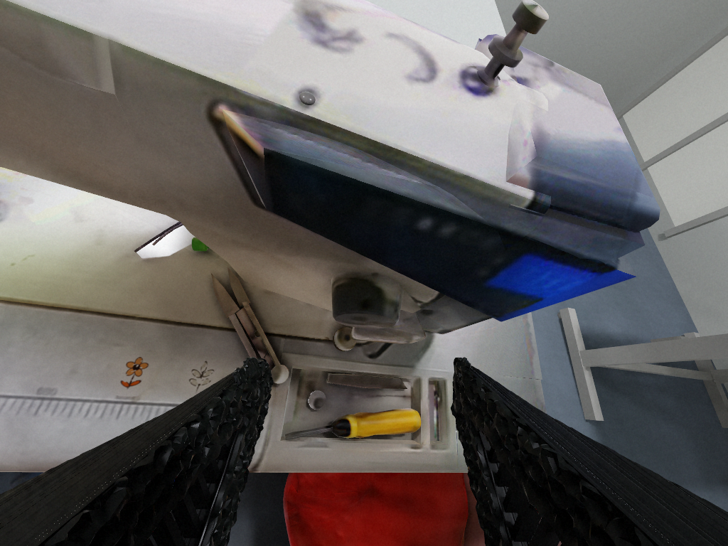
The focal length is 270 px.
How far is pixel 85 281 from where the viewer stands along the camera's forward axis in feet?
0.770

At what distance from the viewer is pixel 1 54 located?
83 mm

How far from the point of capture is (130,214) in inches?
10.48

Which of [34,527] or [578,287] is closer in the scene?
[34,527]

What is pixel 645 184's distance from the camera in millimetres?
139

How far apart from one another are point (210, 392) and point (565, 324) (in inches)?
67.32

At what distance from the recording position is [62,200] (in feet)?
0.828

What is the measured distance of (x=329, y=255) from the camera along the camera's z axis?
0.557 feet

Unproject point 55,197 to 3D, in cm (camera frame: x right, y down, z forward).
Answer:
(-28.7, -7.0, 25.2)

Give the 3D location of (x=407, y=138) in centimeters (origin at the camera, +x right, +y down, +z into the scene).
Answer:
(1.7, -5.4, 10.8)

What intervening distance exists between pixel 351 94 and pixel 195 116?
58 millimetres

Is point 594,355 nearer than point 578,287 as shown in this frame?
No

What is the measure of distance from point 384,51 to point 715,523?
0.152 metres

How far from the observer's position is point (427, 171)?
11.4 cm

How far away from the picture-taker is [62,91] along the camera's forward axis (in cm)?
9.1

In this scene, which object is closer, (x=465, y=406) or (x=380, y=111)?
(x=465, y=406)

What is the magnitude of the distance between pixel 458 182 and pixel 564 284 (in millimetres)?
113
